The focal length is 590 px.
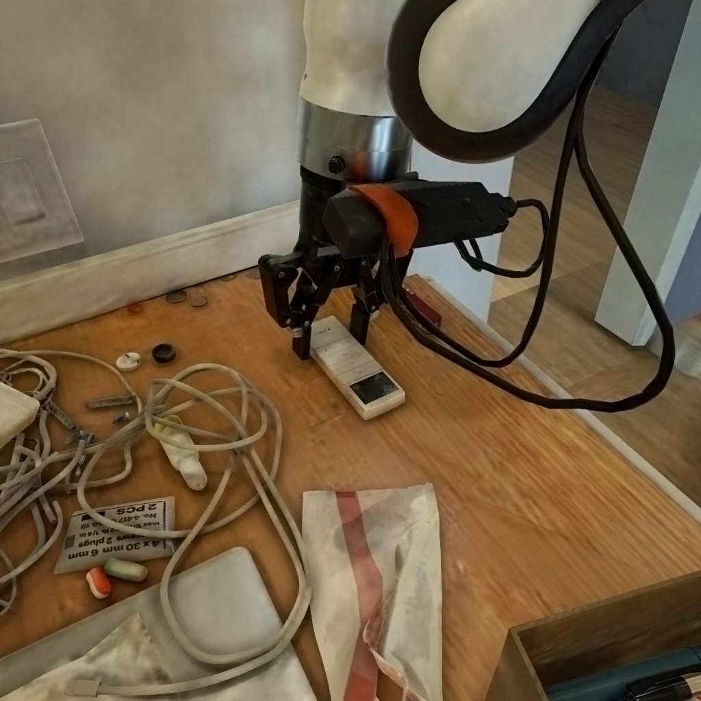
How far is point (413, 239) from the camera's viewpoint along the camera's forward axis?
1.297ft

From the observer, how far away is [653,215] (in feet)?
4.79

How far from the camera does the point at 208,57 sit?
21.68 inches

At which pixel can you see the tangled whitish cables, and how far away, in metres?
(288,629), 0.358 metres

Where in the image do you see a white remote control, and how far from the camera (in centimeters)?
(349, 374), 52.8 centimeters

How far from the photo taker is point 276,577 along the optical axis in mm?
403

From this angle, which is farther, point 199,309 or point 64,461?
point 199,309

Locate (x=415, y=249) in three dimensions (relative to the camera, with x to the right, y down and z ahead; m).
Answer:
(0.071, -0.111, 0.650)

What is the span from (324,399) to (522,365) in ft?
0.63

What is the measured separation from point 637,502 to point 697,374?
1350 mm

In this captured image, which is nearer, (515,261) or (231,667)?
(231,667)

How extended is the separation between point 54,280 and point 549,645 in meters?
0.54

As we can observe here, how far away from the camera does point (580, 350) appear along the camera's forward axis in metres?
1.67

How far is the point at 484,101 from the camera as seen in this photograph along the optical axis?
0.29 meters

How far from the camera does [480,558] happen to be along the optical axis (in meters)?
0.41

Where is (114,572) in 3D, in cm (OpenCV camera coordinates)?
(-16.0, 15.0, 40.0)

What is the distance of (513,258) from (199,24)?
65.10 inches

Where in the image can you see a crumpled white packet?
[374, 556]

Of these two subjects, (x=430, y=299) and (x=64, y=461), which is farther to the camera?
(x=430, y=299)

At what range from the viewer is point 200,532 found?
16.69 inches
